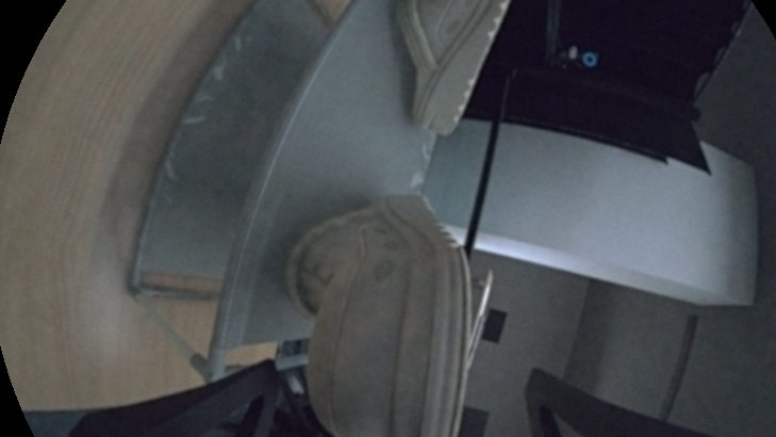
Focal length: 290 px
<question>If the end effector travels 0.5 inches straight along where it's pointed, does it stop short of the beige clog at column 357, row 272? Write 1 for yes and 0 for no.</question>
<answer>1</answer>
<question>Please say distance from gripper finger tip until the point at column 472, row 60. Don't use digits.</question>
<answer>eleven inches</answer>
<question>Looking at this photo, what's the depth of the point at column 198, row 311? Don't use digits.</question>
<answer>twelve inches</answer>
